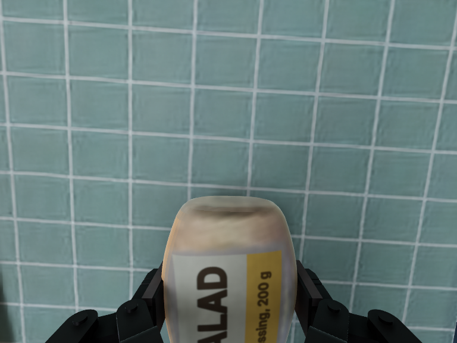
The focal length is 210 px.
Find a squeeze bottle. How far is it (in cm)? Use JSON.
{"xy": [204, 282], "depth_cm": 10.4}
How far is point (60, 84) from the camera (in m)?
0.161
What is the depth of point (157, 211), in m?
0.174
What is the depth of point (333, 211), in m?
0.174
